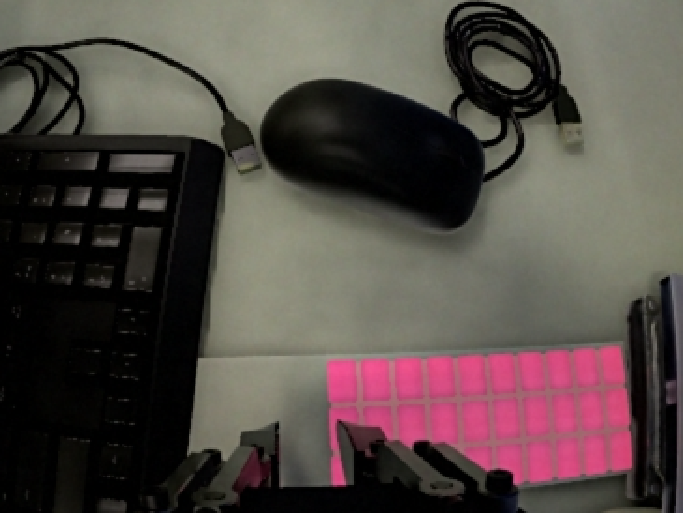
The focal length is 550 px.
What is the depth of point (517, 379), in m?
0.24
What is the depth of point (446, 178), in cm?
24.2
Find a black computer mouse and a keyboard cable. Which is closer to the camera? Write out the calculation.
Black computer mouse: pixel (384, 145), depth ≈ 23.6 cm
Keyboard cable: pixel (238, 145), depth ≈ 26.7 cm
Comparison: 23.6 < 26.7
Closer: black computer mouse
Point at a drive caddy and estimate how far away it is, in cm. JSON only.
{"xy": [682, 352], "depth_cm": 21.7}
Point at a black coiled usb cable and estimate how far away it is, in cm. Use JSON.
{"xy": [453, 43], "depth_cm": 28.3}
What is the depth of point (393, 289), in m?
0.26
